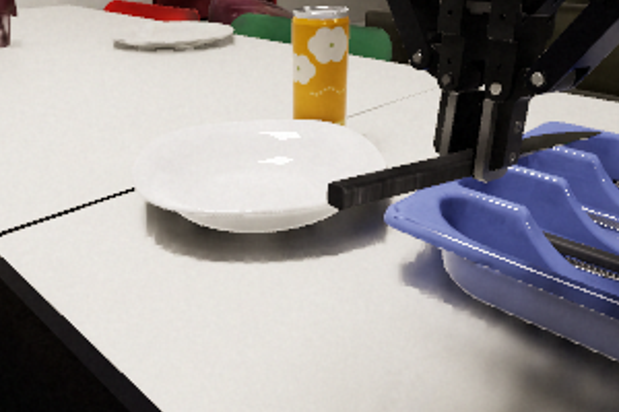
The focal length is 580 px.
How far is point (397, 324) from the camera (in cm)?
35.2
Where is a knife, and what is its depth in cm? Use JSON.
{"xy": [421, 172], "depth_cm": 24.8}
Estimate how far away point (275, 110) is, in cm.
77.2
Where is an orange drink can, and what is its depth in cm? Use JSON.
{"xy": [310, 64], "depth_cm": 58.0}
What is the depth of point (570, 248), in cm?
40.8
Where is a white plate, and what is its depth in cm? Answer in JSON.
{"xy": [265, 167], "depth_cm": 57.2}
